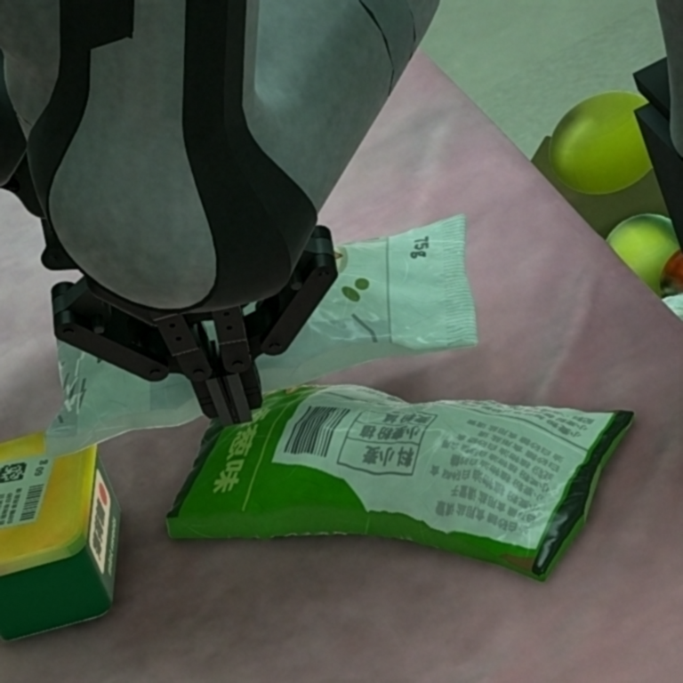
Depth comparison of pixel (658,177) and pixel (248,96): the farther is pixel (658,177).
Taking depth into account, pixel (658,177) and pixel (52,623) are 0.43 m apart.
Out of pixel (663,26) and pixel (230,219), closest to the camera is pixel (230,219).
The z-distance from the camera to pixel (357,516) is 1.22 m.
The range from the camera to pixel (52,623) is 1.25 m.
